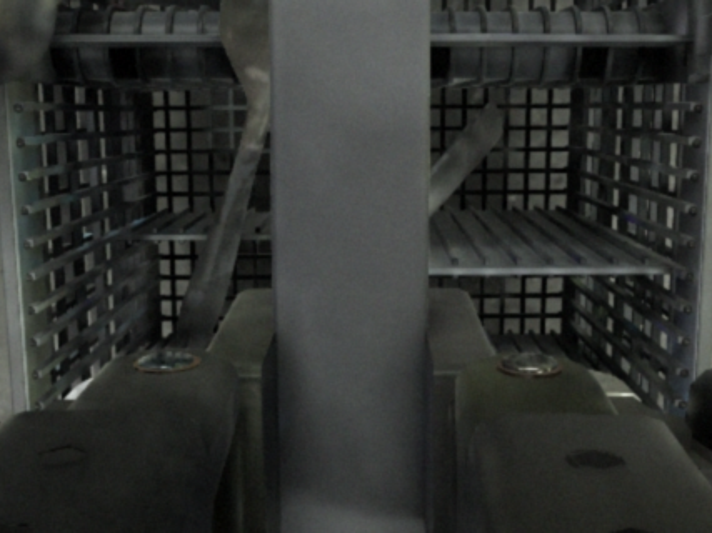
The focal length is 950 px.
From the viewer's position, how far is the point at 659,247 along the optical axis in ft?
0.736

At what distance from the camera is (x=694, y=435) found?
0.074 metres

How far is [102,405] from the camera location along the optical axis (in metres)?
0.069

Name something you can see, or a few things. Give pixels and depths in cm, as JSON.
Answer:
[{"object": "grey cutlery box", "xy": [340, 227], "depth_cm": 9.9}, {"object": "silver fork", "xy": [220, 244], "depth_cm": 25.3}]

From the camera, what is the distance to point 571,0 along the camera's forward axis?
1.109 feet

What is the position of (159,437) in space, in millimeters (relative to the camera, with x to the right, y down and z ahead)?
(-11, 9, 52)

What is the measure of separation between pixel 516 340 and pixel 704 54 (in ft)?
0.438

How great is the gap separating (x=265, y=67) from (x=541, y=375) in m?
0.140

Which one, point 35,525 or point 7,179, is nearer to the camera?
point 35,525

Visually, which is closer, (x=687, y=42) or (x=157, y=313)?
(x=687, y=42)

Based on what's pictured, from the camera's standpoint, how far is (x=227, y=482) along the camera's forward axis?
0.079 m

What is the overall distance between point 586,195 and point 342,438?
201 mm

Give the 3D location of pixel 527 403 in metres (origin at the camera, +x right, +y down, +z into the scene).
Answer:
(0.013, 0.010, 0.069)

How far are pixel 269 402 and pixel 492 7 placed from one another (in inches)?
10.72

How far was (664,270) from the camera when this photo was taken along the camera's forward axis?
207 millimetres

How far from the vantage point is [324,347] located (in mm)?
100

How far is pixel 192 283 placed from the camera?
27.8 cm

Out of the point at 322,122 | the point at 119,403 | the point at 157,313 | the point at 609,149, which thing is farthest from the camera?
the point at 157,313
